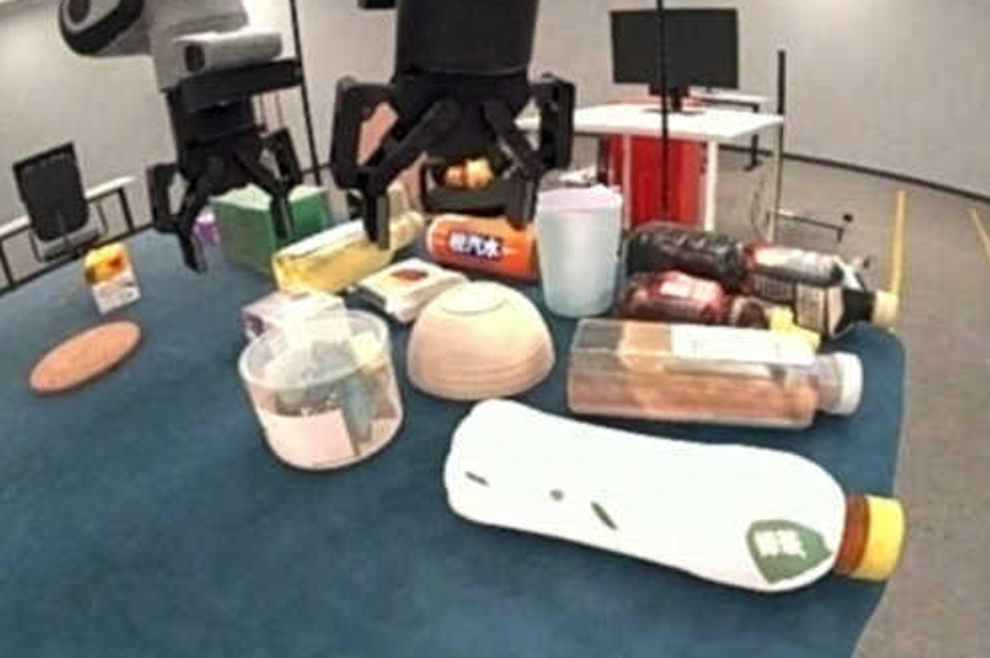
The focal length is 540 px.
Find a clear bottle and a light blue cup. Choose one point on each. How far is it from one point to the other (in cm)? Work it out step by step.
Clear bottle: pixel (790, 396), depth ~ 29.3 cm
Light blue cup: pixel (579, 235), depth ~ 43.8 cm
Difference across the image ~ 16.5 cm
Depth difference = 43.8 - 29.3 = 14.5 cm
Total distance = sqrt(difference across the image**2 + depth difference**2) = sqrt(16.5**2 + 14.5**2) = 22.0 cm
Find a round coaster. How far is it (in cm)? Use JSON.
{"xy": [77, 360], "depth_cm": 48.4}
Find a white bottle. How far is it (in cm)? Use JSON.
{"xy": [772, 496], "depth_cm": 19.6}
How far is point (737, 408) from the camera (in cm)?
30.8
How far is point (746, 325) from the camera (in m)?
0.37
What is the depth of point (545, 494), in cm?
23.6
